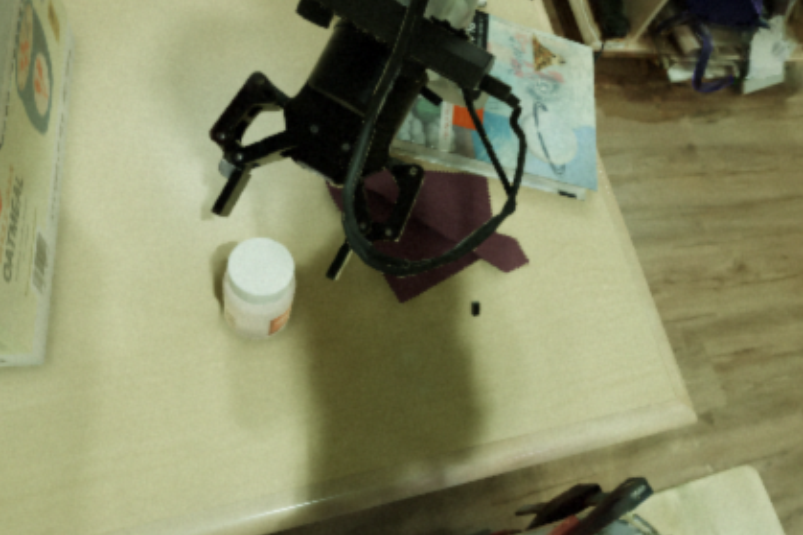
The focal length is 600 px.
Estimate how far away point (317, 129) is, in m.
0.421
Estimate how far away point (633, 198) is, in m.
1.729
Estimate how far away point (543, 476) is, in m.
1.327
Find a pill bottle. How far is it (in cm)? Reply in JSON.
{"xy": [259, 323], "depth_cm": 44.2}
